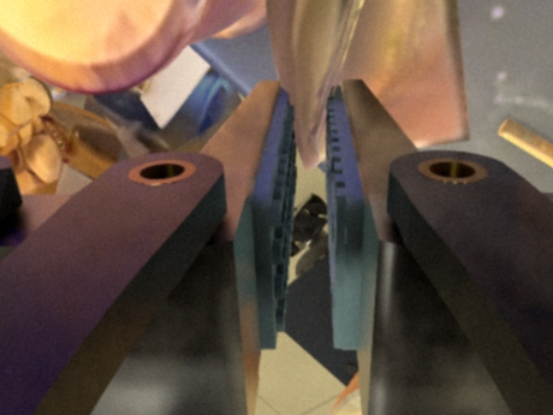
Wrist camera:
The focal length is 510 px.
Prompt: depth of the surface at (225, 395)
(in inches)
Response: That's 2.0 in.

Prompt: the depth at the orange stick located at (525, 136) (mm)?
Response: About 214 mm.

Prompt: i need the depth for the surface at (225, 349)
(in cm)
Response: It's 4.8 cm away.

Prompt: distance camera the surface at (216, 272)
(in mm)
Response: Looks like 45 mm.

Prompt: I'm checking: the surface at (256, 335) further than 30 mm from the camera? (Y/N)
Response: Y

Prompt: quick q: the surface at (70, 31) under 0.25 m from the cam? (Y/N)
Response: Y

